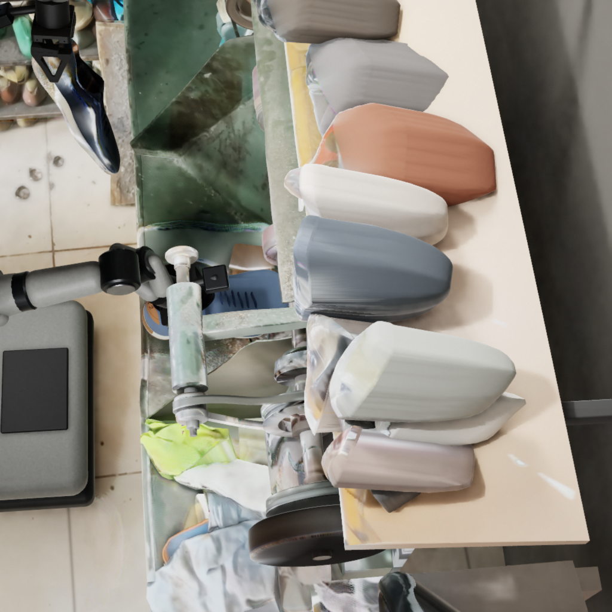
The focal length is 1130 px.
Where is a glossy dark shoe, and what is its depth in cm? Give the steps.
Location: (86, 90)
Opposite edges: (65, 120), (103, 97)
Apparent span = sqrt((103 - 65)^2 + (120 - 97)^2) = 44 px
Real span ≈ 8.1 cm
Distance = focal length * real span / apparent span = 1130 * 8.1 / 44 = 208.0 cm
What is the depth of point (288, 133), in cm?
167.6
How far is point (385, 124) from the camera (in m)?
1.554
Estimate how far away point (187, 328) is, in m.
1.550
